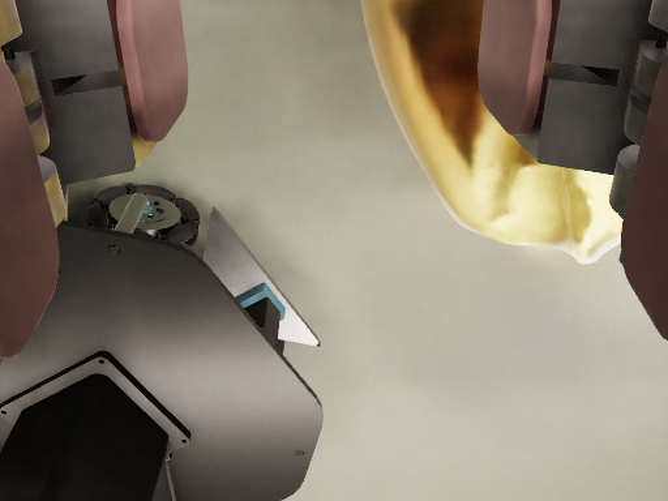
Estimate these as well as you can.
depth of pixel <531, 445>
Maybe 129.5 centimeters.

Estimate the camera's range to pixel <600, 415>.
Looks like 125.5 centimeters.

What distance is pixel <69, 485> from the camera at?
The depth is 68.5 centimeters.

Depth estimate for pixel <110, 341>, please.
Roughly 80.3 centimeters from the viewpoint.

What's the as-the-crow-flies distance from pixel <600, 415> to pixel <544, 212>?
Estimated: 79.5 centimeters.

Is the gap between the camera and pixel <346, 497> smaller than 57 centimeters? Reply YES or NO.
NO

